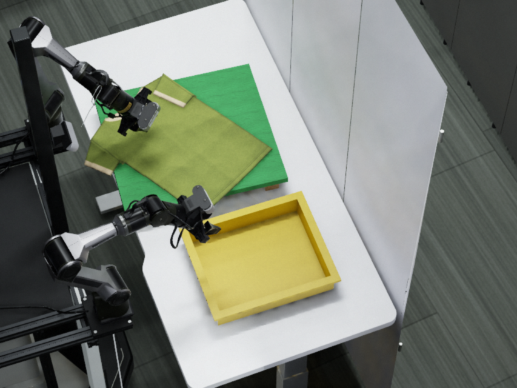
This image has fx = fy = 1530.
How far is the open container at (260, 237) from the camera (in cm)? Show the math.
True size ≈ 36.1 cm
Opposite edges: (197, 277), (322, 237)
Size in the image = √((322 − 197)² + (277 − 237)²) = 131 px
Distance = focal length × true size ÷ size in the image = 1530 × 36.1 ÷ 131 = 421.6 cm
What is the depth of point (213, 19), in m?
4.67
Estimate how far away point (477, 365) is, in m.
4.90
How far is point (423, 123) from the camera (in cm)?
346.4
